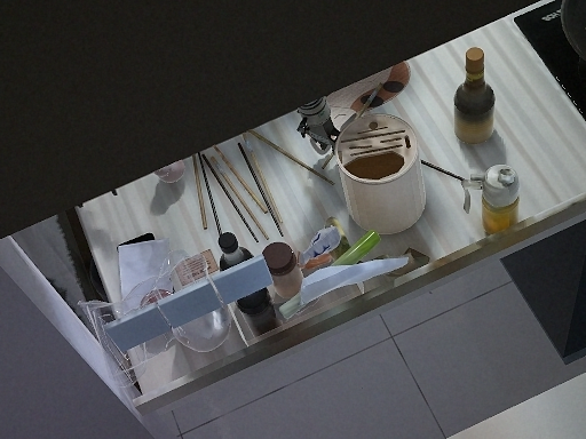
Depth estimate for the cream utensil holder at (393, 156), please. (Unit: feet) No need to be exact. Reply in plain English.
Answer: 6 feet, roughly.
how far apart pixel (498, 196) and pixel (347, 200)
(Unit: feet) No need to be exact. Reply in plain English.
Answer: 1 foot or so.
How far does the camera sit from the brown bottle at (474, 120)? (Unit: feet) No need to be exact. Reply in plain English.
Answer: That's 6 feet.
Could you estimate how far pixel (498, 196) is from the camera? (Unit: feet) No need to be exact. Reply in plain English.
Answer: The depth is 6 feet.
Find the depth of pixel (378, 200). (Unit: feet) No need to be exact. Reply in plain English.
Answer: It's 6 feet away.
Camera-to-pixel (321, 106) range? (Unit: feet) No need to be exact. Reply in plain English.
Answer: It's roughly 6 feet from the lens.
